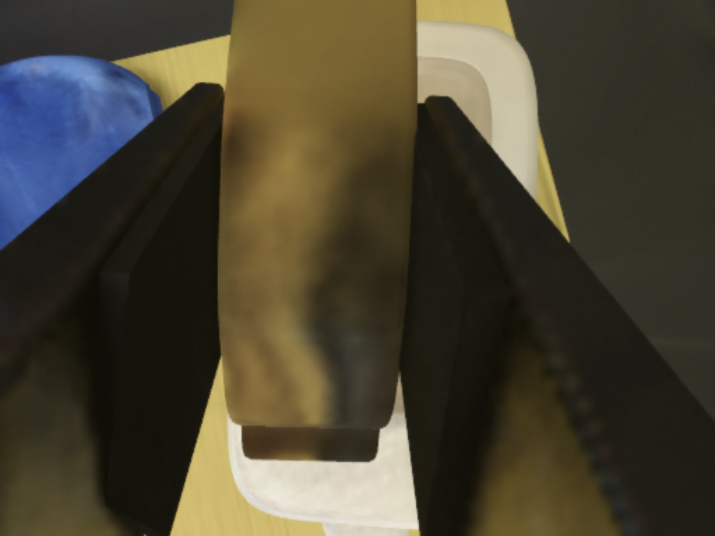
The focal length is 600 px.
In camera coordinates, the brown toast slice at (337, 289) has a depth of 3 in.
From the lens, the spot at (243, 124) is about 3 in away.
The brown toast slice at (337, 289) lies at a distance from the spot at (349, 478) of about 7 in.
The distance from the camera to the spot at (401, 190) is 3 in.
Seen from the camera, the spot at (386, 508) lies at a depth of 9 in.
